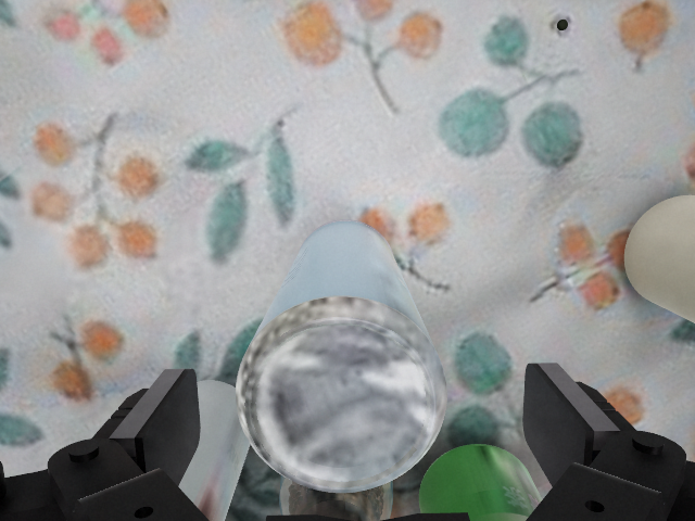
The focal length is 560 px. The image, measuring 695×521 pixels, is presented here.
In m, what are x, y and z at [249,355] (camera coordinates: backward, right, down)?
(-0.140, -0.025, 0.024)

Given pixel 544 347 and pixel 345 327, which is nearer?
pixel 345 327

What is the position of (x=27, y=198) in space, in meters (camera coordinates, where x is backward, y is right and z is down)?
(-0.279, -0.160, -0.031)

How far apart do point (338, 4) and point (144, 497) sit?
23.7 cm

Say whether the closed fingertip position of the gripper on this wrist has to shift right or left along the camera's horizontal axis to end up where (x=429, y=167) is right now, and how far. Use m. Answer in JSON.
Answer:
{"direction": "right", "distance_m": 0.037}

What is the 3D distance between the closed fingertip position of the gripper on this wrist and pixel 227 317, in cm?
15.6

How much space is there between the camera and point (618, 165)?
27.4 cm

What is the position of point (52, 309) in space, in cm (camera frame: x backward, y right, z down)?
(-29.2, -15.5, 2.6)

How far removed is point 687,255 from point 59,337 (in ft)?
0.998

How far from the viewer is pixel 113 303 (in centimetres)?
29.1

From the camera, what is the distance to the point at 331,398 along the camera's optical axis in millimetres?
145

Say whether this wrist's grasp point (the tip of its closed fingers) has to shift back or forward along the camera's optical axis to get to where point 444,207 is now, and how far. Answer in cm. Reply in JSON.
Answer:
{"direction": "forward", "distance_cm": 12.8}

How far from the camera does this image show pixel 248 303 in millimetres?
290

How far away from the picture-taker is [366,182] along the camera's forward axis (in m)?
0.277

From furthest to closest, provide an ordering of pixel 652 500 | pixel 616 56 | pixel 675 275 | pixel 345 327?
pixel 616 56 → pixel 675 275 → pixel 345 327 → pixel 652 500

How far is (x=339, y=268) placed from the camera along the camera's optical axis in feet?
0.559

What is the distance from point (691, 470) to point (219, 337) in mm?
234

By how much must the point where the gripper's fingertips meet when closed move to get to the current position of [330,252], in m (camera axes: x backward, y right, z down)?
(-0.047, -0.010, -0.038)

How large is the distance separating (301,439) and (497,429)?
0.629 ft

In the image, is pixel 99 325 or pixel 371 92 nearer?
pixel 371 92

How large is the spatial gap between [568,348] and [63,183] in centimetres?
27.3

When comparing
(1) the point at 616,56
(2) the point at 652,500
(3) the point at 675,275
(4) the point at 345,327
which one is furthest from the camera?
(1) the point at 616,56

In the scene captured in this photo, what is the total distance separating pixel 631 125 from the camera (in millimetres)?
270

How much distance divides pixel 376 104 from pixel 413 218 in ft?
0.193

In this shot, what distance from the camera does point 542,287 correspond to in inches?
11.34

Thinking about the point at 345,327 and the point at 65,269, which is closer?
the point at 345,327

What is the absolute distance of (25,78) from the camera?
0.266 m
